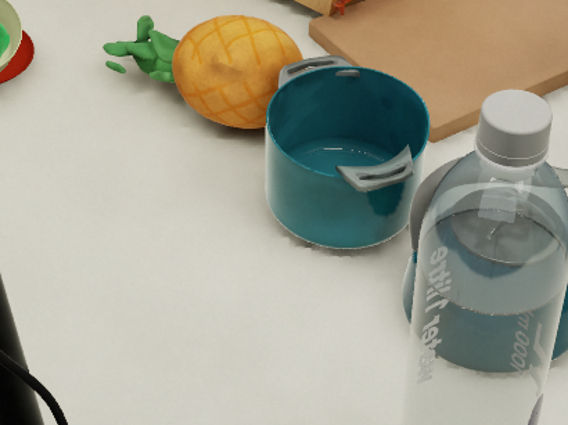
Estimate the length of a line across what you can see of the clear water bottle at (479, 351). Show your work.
True size: about 7.1 cm
Opposite edges: (408, 340), (551, 362)
Size in the image = sqrt((551 - 408)^2 + (362 - 340)^2) = 145 px
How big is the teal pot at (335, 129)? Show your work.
True size: about 13.5 cm
Opposite edges: (328, 247), (356, 66)
Size in the image = sqrt((356 - 328)^2 + (247 - 66)^2) = 183 px
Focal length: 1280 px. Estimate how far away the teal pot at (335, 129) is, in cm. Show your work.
Distance = focal length * true size / size in the image = 1280 * 13.5 / 183 = 94.4 cm
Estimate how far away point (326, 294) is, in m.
0.869
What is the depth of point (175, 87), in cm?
103.3
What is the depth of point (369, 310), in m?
0.860
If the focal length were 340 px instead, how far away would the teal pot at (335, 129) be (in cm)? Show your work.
Distance = focal length * true size / size in the image = 340 * 13.5 / 183 = 25.1 cm
